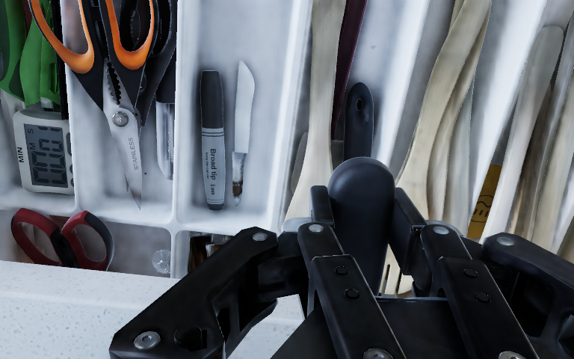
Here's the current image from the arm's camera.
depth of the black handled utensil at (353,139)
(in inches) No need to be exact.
Approximately 14 in
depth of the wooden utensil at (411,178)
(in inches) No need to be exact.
Approximately 13 in
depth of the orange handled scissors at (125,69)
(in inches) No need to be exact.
Approximately 12 in
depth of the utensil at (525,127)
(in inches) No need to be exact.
Approximately 13 in
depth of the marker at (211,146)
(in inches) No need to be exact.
Approximately 14 in
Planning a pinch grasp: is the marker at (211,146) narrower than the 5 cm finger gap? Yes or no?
Yes
